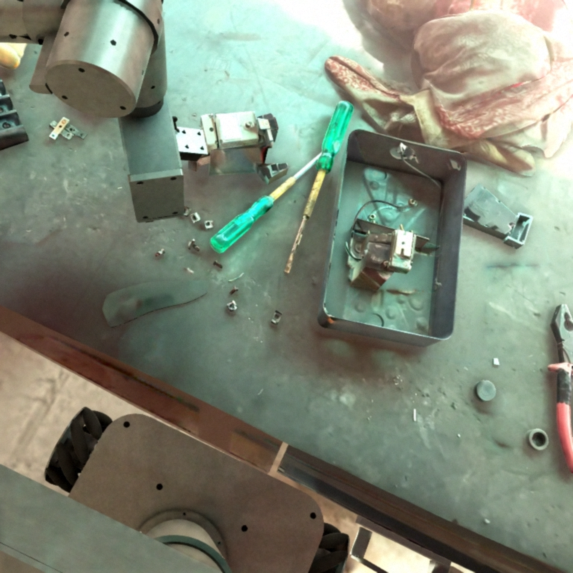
In the comparison between pixel (115, 459) and pixel (448, 166), the closer to the camera is pixel (448, 166).
The red handled pliers seen at (558, 327) are at a depth of 72.9 cm.
The camera depth at the green screwdriver seen at (335, 135) is 75.2 cm.
The 3D distance between pixel (115, 459) and pixel (267, 167) comes to 79.2 cm.
The camera is separated from the round cap seen at (483, 395) by 69.1 cm.
The actual distance between the round cap seen at (483, 395) and the green screwdriver seen at (335, 135) is close to 34.0 cm.
